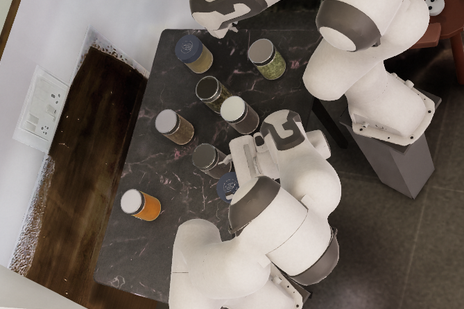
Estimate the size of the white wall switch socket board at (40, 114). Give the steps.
True span: about 24.1 cm
Endpoints: (30, 146), (53, 74)
Span in the image = sqrt((53 - 30)^2 + (146 - 74)^2) = 76 px
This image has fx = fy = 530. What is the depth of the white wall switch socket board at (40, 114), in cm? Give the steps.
Distance from the camera = focal length * true span / span in the image = 530 * 24.1 / 76 = 168.1 cm
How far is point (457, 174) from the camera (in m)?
1.998
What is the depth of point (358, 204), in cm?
214.4
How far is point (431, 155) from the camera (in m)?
2.057
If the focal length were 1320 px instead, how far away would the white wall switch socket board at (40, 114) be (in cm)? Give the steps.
Distance from the camera = focal length * true span / span in the image = 1320 * 24.1 / 76 = 418.6 cm
